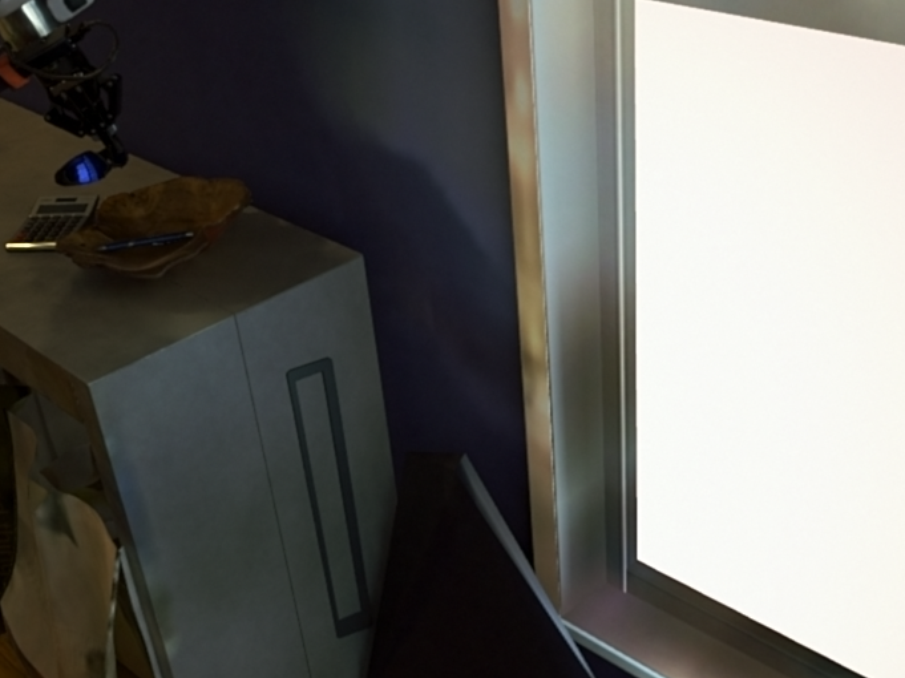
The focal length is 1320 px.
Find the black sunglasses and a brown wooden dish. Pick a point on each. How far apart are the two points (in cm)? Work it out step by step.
Black sunglasses: at (75, 173), depth ≈ 184.7 cm
Brown wooden dish: at (207, 200), depth ≈ 198.6 cm
Difference in the image plane ≈ 16.2 cm
Depth difference = 198.6 - 184.7 = 13.9 cm
Total distance = sqrt(difference in the image plane^2 + depth difference^2) = sqrt(16.2^2 + 13.9^2) = 21.3 cm
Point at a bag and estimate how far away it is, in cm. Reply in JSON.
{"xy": [69, 620], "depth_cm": 209.7}
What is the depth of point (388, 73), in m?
1.69
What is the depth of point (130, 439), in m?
1.71
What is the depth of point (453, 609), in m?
1.91
